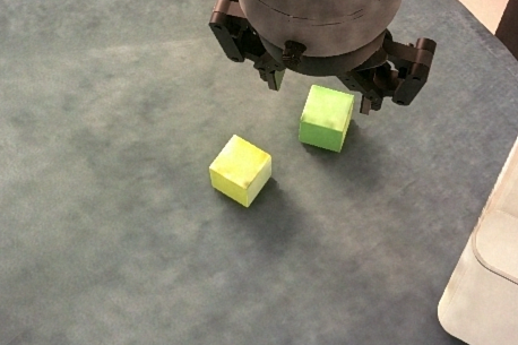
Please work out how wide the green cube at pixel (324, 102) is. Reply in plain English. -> Close to 36 mm.
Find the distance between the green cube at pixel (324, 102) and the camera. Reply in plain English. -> 655 mm from the camera.
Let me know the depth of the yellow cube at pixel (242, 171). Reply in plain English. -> Estimated at 627 mm.
